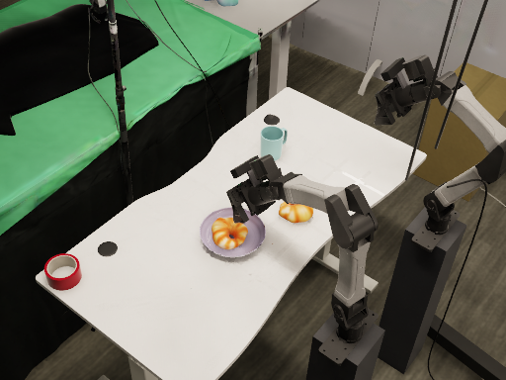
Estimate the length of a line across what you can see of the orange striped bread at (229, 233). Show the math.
Actual size ≈ 10.7 cm
Opposite edges: (212, 233), (248, 233)
Size in pixels = 248 − 212 = 36 px
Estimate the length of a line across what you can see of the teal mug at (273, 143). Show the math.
Actual size ≈ 7.6 cm
Opposite edges: (260, 140), (282, 145)
Size in pixels = √((282 − 260)² + (145 − 140)²) = 23 px
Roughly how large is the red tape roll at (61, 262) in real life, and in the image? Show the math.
Actual size ≈ 9.6 cm
Opposite edges: (45, 276), (80, 267)
Size in pixels = √((80 − 45)² + (276 − 267)²) = 36 px
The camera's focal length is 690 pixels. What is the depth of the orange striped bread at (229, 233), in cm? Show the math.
Depth = focal length × actual size / size in pixels = 690 × 10.7 / 36 = 205.1 cm
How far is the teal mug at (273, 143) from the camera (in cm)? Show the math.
Depth = focal length × actual size / size in pixels = 690 × 7.6 / 23 = 228.0 cm
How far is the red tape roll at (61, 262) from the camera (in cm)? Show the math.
Depth = focal length × actual size / size in pixels = 690 × 9.6 / 36 = 184.0 cm
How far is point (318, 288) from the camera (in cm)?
281.8
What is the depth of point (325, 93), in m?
3.773
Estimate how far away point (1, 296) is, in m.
2.178
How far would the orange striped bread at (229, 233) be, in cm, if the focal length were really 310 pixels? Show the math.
Depth = focal length × actual size / size in pixels = 310 × 10.7 / 36 = 92.1 cm
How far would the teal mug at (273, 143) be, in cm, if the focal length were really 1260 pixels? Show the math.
Depth = focal length × actual size / size in pixels = 1260 × 7.6 / 23 = 416.3 cm
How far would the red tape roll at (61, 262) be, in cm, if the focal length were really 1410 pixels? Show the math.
Depth = focal length × actual size / size in pixels = 1410 × 9.6 / 36 = 376.0 cm
